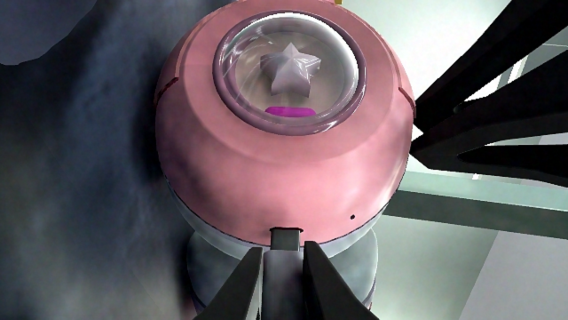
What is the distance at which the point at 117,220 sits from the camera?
12.9 centimetres

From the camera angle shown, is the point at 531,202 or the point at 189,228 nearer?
the point at 189,228

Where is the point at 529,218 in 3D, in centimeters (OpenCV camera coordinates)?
(26.5, 6.3, 47.1)

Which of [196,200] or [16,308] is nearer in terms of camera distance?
[16,308]

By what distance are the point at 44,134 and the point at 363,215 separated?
0.09m

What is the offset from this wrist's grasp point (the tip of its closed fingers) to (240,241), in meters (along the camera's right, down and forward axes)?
(-0.012, -0.003, 0.015)

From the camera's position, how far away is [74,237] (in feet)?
0.35

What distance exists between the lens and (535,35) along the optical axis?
0.362ft

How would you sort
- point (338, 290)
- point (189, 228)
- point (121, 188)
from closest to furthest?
point (338, 290)
point (121, 188)
point (189, 228)

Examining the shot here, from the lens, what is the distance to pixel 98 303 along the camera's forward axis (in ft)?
0.40

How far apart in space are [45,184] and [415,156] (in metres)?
0.11

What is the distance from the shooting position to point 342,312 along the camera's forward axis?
72mm

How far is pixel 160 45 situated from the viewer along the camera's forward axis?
14.3 centimetres

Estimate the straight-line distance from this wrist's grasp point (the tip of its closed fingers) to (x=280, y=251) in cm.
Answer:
0.4

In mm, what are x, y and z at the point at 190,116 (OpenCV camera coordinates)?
(-26, -12, 120)

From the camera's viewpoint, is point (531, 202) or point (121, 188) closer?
point (121, 188)

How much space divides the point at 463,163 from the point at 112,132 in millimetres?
106

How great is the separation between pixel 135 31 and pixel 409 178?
1.370 ft

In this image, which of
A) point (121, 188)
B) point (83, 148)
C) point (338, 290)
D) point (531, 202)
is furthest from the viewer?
point (531, 202)

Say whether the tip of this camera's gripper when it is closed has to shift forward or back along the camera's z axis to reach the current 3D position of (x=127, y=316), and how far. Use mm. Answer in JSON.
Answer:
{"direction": "forward", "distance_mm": 27}

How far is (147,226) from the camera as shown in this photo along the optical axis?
0.495 feet

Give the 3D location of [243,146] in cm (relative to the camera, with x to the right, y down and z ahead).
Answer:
(-1.1, -0.4, 11.4)

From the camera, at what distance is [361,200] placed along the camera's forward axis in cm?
12.3

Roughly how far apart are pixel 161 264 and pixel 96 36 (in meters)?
0.09

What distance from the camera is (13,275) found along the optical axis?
0.287ft

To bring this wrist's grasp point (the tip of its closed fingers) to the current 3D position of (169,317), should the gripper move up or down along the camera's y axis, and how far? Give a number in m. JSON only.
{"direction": "down", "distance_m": 0.038}

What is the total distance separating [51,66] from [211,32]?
0.175ft
